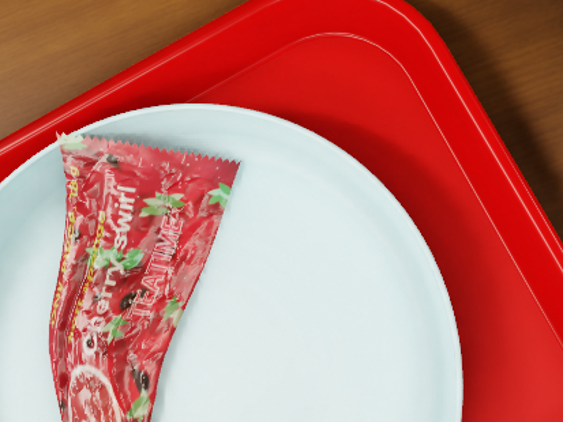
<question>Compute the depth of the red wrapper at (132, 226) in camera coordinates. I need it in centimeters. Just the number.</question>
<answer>24.1</answer>
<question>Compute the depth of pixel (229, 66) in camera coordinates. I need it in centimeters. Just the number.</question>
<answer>24.7</answer>
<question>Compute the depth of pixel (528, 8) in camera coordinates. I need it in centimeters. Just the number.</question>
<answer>21.8</answer>
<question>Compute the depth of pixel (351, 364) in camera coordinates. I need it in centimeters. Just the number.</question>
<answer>22.0</answer>
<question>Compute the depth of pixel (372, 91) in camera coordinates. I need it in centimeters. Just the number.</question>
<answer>23.1</answer>
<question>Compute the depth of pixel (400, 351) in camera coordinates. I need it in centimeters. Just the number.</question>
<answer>21.4</answer>
